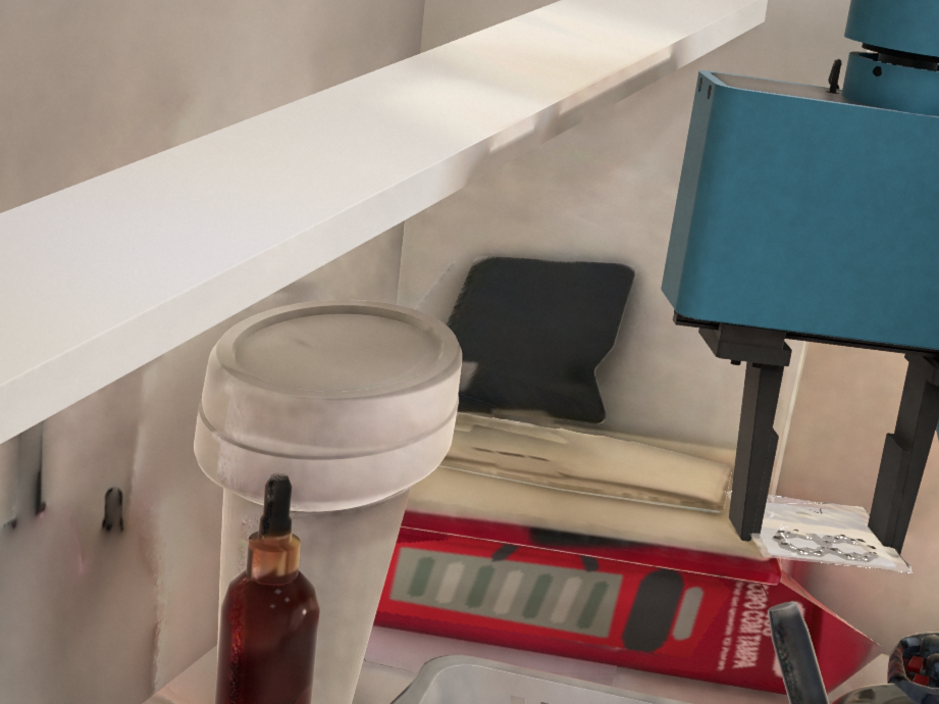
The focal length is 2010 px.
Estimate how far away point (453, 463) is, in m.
1.122
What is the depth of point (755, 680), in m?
1.101
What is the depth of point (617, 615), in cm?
110.1
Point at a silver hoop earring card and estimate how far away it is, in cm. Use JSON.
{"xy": [792, 522], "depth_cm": 76.2}
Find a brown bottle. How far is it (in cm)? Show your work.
Position in the image: (260, 644)
Endpoints: (219, 634), (317, 641)
Size in pixels = √((317 - 219)² + (641 - 634)²) = 98 px
True size ≈ 4.3 cm
Distance = focal length × true size / size in pixels = 2010 × 4.3 / 98 = 88.2 cm
